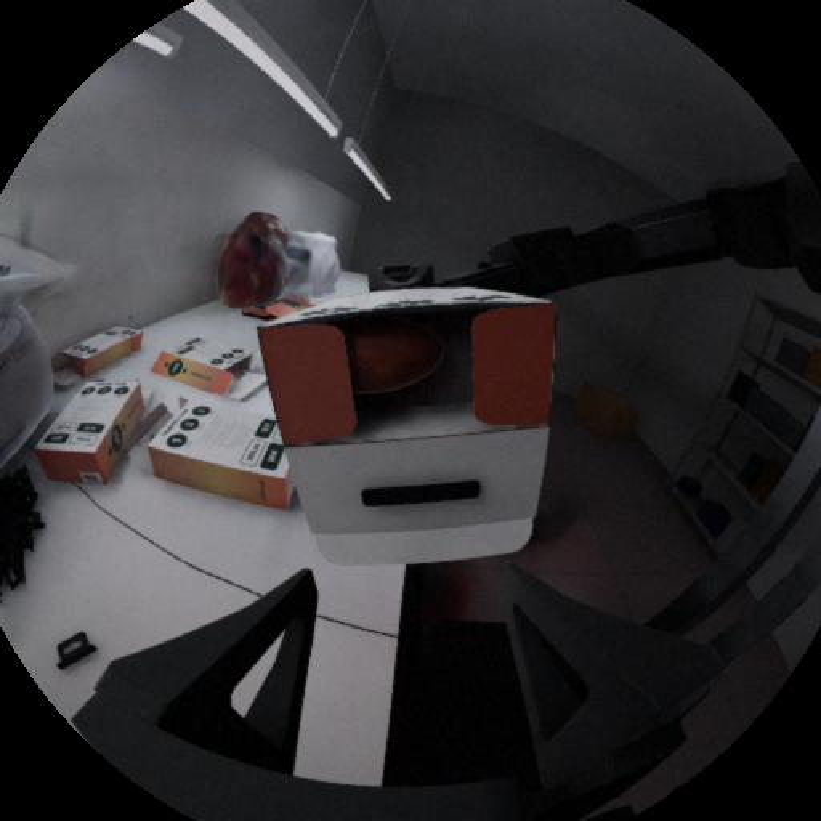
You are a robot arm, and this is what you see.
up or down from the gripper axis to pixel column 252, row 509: Down.
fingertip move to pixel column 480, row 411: 30 mm to the right / 50 mm up / 42 mm forward.
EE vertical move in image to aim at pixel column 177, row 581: Down.
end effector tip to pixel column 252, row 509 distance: 309 mm.
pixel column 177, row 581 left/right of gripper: Left.
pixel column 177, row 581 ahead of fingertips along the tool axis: 97 mm.
